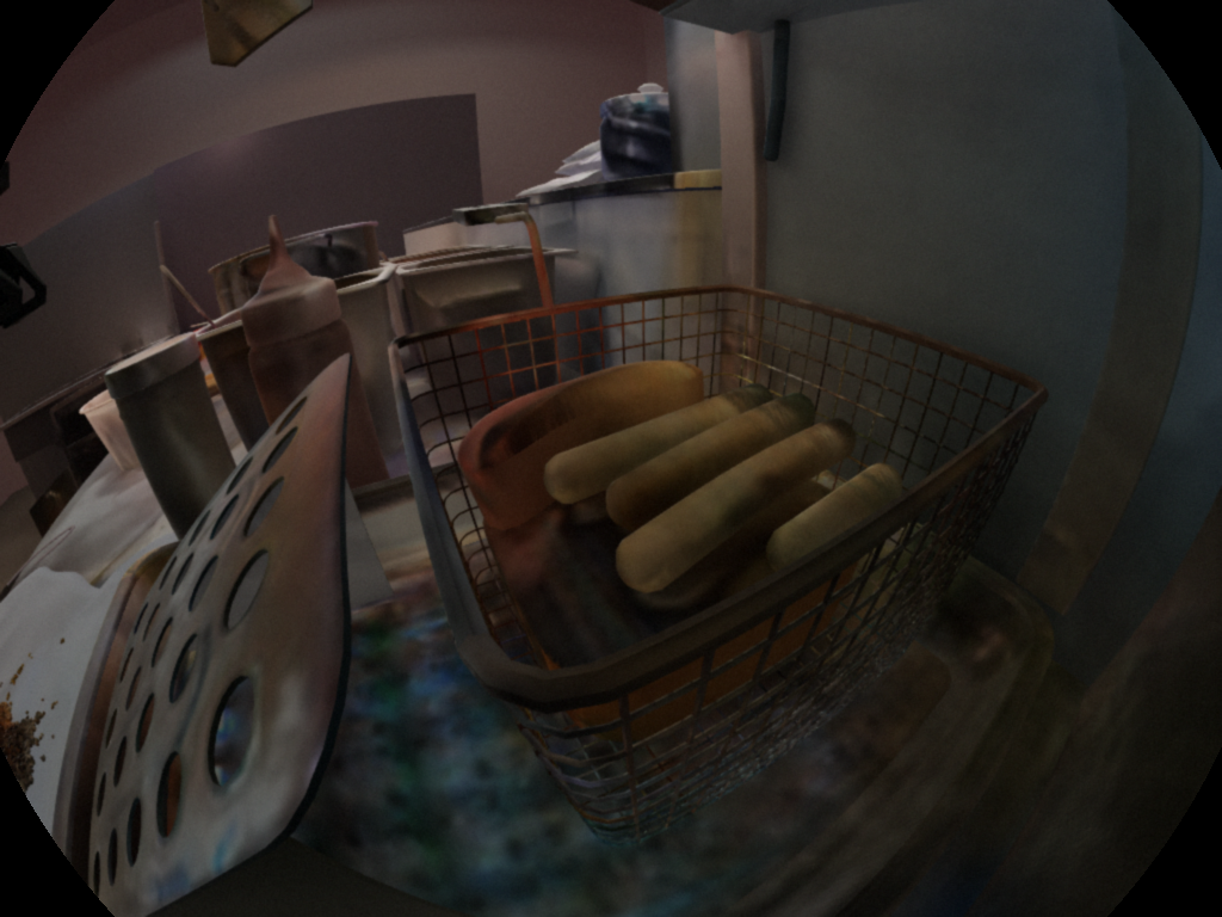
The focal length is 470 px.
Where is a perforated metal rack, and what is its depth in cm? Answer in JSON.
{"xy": [279, 541], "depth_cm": 7.0}
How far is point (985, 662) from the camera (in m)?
0.138
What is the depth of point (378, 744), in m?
0.142
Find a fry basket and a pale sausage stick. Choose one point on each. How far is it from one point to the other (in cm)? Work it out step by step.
Fry basket: pixel (714, 631), depth ≈ 4.5 cm
Pale sausage stick: pixel (653, 551), depth ≈ 12.1 cm
Gap in the image plane ≈ 0.7 cm
Depth gap = 12.1 − 4.5 = 7.6 cm
Distance = √(gap in the image plane² + depth gap²) = √(0.7² + 7.6²) = 7.6 cm
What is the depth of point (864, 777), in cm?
12.1
